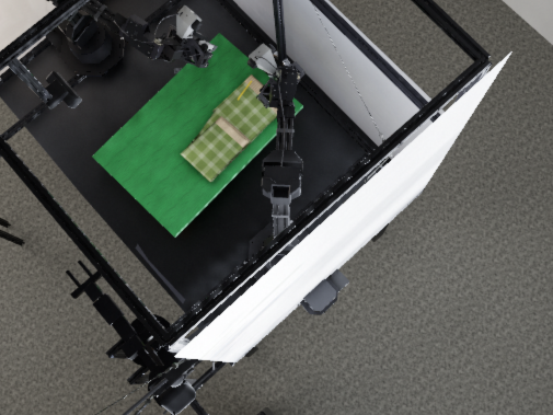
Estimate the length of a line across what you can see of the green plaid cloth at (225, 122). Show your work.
True span ≈ 15.5 cm
Edge pixels: (213, 110), (247, 145)
Span in pixels = sqrt((247 - 213)^2 + (145 - 110)^2) = 49 px
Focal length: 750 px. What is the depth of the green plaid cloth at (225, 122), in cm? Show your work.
Distance from the camera = focal length * true span / span in pixels = 750 * 15.5 / 49 = 237.2 cm
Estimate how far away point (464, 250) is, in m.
2.942
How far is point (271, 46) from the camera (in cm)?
209.9
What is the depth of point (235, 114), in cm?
227.9
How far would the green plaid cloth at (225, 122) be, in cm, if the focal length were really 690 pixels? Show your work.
Distance from the camera = focal length * true span / span in pixels = 690 * 15.5 / 49 = 218.3 cm
